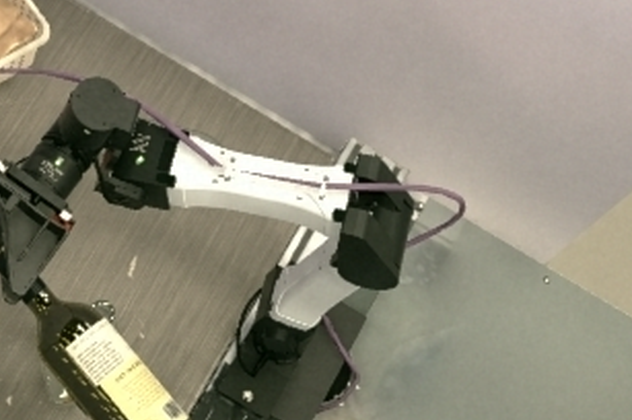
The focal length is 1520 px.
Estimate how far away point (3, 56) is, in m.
1.924
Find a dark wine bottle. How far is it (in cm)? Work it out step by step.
Position in the image: (108, 363)
Edges: (82, 410), (141, 360)
Apparent size = sqrt((141 - 82)^2 + (410 - 360)^2) = 77 px
Physical size ≈ 7.3 cm
Depth = focal length * physical size / apparent size = 1520 * 7.3 / 77 = 144.1 cm
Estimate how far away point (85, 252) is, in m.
1.926
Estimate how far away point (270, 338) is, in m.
1.774
